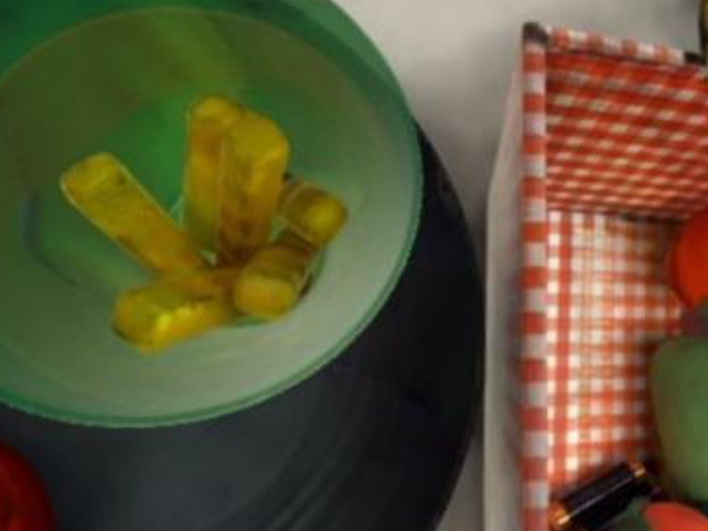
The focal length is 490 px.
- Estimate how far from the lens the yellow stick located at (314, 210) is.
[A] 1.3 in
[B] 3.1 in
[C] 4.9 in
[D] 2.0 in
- C
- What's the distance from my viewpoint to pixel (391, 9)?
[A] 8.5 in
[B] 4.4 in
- A
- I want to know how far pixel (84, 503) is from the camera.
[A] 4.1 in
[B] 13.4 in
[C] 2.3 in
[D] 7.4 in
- D
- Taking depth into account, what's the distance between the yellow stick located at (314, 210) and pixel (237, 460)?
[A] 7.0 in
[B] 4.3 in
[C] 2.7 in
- B
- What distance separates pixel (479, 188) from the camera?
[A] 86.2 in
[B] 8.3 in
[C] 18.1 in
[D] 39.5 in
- B
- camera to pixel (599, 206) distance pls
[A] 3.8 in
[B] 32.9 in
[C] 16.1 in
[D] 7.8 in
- D
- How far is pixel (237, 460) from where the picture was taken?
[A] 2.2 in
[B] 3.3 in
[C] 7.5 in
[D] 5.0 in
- C
